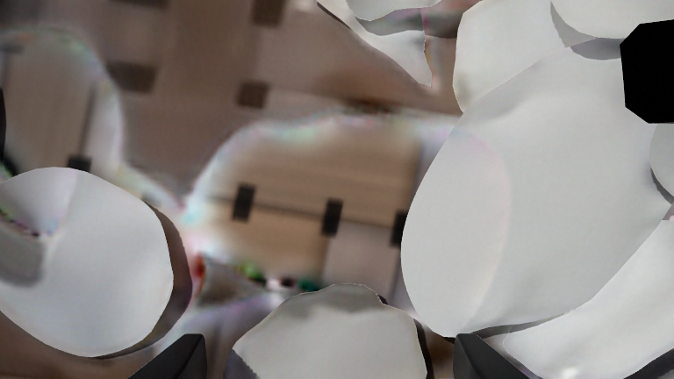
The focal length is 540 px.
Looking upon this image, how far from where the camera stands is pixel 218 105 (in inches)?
4.99

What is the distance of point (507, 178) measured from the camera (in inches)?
4.80

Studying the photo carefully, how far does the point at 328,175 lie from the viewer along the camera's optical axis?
0.419 ft

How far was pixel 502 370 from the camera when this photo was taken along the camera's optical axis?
101 mm

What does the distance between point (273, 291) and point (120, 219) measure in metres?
0.038

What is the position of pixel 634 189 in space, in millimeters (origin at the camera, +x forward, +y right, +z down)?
(124, 68, 0)

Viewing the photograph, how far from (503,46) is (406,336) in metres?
0.068

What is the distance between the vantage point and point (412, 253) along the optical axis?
12.3 cm

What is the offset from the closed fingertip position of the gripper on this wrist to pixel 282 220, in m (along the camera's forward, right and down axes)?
(0.008, -0.012, -0.029)

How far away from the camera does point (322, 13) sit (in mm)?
125

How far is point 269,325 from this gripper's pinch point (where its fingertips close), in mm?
15

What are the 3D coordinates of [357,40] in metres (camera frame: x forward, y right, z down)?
(0.125, 0.005, -0.034)

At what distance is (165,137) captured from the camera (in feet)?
0.416

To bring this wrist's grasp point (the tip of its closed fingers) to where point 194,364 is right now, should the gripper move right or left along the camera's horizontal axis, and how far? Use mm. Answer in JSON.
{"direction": "left", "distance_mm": 27}

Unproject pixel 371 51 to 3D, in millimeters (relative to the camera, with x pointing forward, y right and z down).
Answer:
(126, 8, -32)

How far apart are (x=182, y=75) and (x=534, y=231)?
0.290 ft

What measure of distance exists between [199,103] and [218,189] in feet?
0.067

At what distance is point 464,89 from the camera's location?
11.7cm

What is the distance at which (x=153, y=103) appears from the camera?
0.126 metres

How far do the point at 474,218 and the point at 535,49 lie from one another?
39 millimetres
